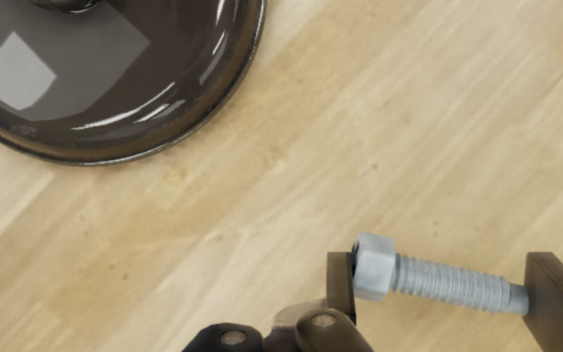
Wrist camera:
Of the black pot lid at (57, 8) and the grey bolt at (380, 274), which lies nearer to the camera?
the grey bolt
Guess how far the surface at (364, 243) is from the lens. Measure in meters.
0.15 meters
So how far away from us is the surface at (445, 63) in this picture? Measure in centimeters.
20 centimeters
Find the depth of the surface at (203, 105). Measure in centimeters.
19 centimeters
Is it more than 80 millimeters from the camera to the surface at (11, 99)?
yes
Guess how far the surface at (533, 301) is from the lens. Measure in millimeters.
151 millimeters
